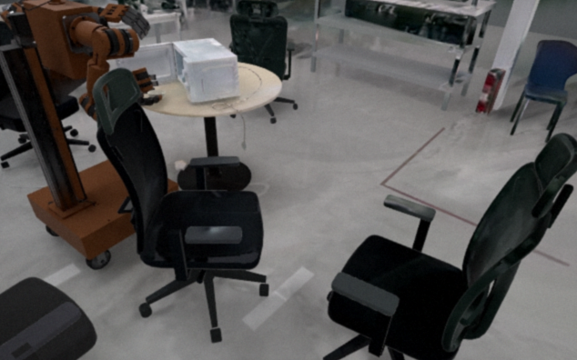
### Where along the depth axis is pixel (15,6), counting from the camera (m)?
1.90m.

### what is the distance from camera to pixel (187,163) minus the distance to pixel (55,153)
[m]
1.14m.

### please estimate depth for pixel (224,76)
[m]
2.24m.

### What's the range from the camera to pixel (102,241) (m)?
2.01m.

